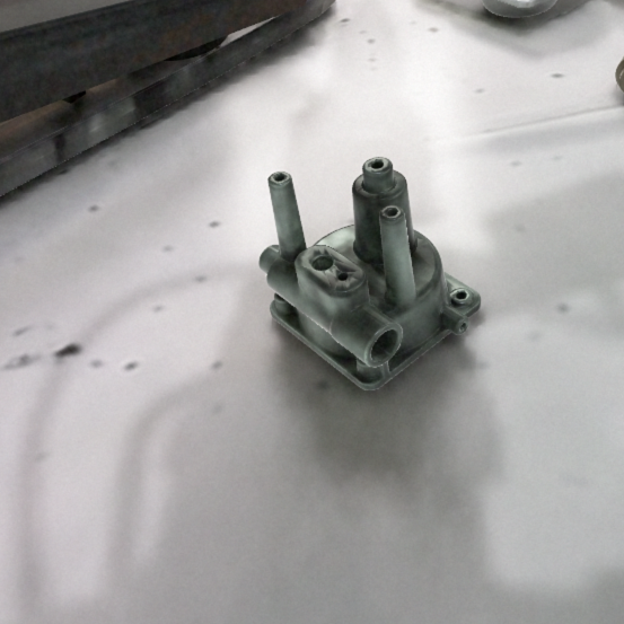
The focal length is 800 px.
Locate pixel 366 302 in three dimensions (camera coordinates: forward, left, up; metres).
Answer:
(0.181, -0.012, 0.002)

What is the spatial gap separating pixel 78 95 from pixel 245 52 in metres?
0.06

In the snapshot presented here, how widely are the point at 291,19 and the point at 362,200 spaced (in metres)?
0.15

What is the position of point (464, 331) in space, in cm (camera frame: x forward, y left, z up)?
(19.3, -3.6, -0.5)

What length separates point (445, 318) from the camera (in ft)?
0.63

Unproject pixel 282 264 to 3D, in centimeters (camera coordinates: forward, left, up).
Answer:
(19.4, 0.7, 1.1)

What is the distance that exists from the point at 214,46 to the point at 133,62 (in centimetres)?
5.8

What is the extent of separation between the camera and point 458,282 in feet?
0.67

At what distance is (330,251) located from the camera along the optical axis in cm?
18.6

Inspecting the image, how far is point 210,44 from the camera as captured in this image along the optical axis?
1.026ft

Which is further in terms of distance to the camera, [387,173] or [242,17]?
[242,17]

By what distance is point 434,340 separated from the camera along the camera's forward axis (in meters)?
0.19

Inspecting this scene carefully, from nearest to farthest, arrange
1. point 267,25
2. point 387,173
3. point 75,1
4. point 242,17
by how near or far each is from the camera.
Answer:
point 387,173 < point 75,1 < point 242,17 < point 267,25

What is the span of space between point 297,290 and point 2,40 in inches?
4.59

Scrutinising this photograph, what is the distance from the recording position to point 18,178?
261mm

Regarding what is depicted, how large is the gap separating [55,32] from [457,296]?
14.0 centimetres

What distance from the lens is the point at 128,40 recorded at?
0.833 feet

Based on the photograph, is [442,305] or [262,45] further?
[262,45]

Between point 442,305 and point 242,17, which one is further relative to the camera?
point 242,17

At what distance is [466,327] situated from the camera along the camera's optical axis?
193 millimetres

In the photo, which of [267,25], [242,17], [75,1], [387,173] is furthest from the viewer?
[267,25]

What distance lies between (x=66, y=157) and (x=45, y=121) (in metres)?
0.03

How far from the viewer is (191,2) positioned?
0.851 ft
